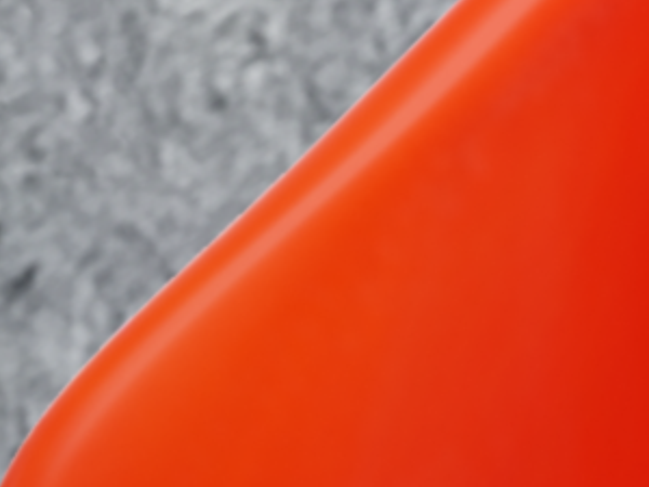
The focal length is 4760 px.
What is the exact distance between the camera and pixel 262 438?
0.801 metres

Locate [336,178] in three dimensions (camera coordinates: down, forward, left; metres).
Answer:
(-0.011, 0.805, -0.002)

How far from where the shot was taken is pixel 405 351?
82.9 centimetres

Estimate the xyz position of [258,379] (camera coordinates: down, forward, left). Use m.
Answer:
(0.023, 0.798, 0.011)

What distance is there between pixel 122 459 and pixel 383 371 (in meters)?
0.062

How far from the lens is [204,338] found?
0.790 metres

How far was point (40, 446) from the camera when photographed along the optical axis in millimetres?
778

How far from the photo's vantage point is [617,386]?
0.896 meters

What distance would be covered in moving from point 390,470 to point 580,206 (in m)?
0.067

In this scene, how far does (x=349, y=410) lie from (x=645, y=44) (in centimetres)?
9.5

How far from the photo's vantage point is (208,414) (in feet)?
2.598

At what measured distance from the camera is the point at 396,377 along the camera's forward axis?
829 millimetres

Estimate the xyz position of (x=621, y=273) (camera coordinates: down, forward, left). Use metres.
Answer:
(0.006, 0.886, -0.055)

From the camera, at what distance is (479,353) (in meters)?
0.854

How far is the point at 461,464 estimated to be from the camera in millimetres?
859
